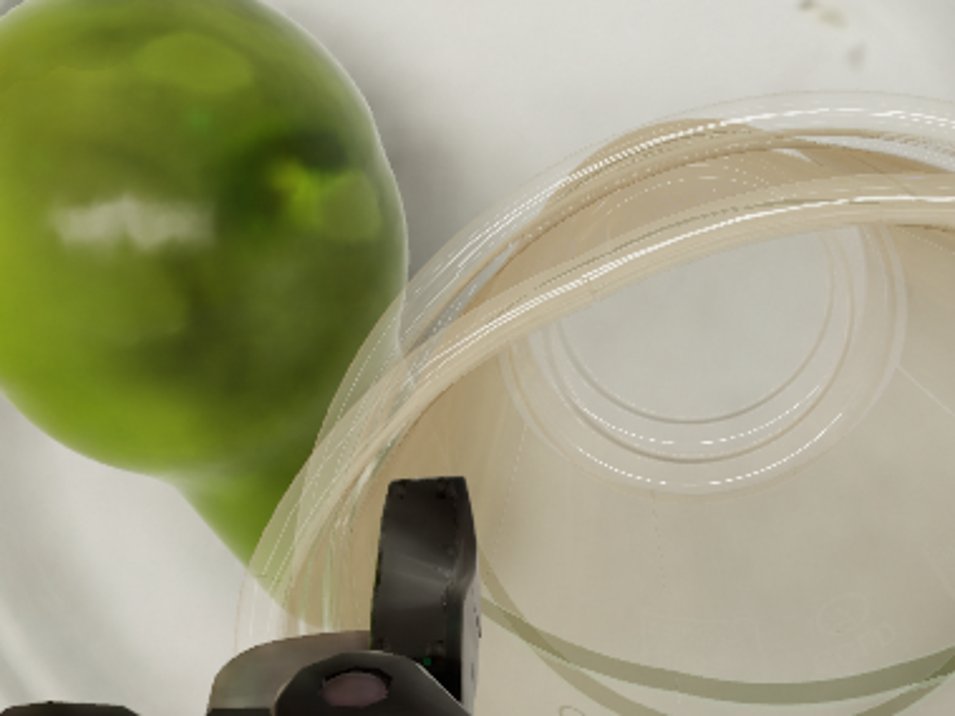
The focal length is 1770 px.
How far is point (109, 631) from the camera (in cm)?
29.1
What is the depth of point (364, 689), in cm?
12.0
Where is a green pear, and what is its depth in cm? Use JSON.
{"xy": [187, 220], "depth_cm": 20.2}
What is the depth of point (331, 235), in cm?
21.4
